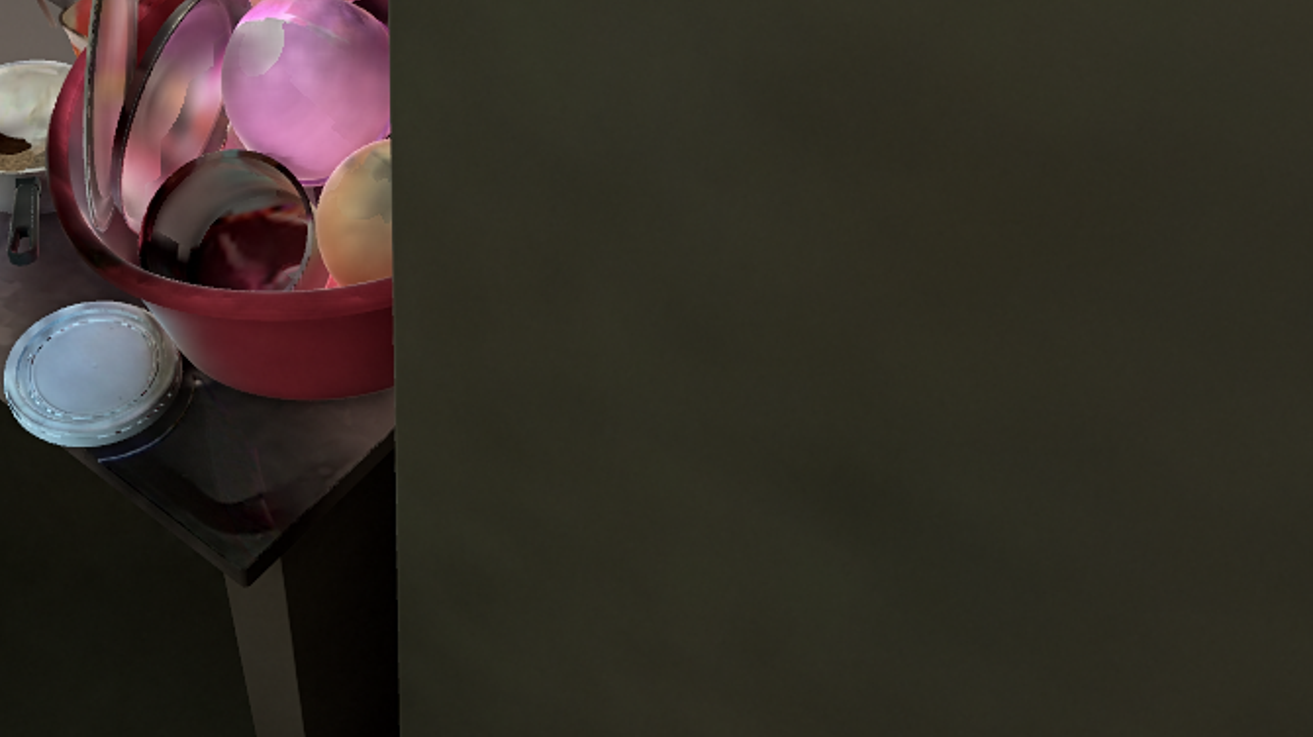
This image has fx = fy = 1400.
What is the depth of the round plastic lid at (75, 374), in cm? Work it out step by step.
Actual size ≈ 15.7 cm
Edges: (3, 374), (182, 374)
Apparent size = 182 - 3 = 179 px
Depth = focal length · actual size / apparent size = 1400 · 15.7 / 179 = 122.8 cm
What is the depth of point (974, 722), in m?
0.852
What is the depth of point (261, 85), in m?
1.250
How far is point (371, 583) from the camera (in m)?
1.469
